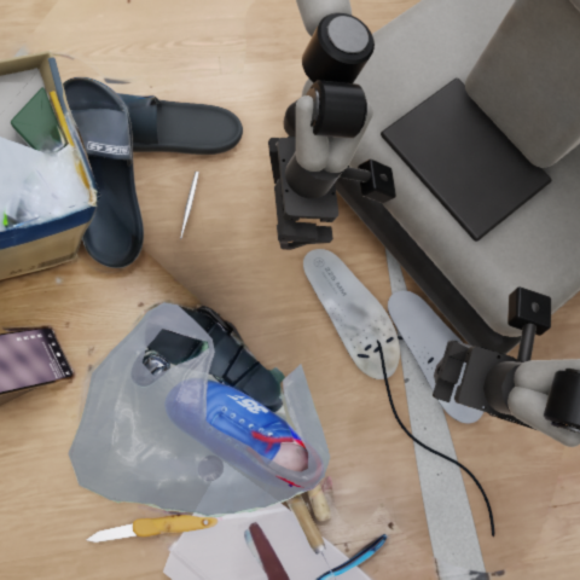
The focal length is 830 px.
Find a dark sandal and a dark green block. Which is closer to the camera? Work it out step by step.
Dark sandal: at (215, 132), depth ≈ 130.8 cm
Dark green block: at (42, 132), depth ≈ 111.1 cm
Depths: 111.1 < 130.8
Answer: dark green block
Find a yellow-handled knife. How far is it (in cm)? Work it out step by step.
Position in the image: (145, 531)
Edge pixels: (95, 533), (217, 519)
Size in the image = √((217 - 95)² + (533 - 519)²) = 123 px
Actual size ≈ 16.6 cm
Distance from the camera = focal length × actual size / size in the image = 830 × 16.6 / 123 = 112.0 cm
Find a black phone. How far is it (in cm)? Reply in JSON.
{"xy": [38, 354], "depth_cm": 115.7}
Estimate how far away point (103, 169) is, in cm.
122.9
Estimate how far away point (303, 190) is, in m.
0.945
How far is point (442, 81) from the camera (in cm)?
118.0
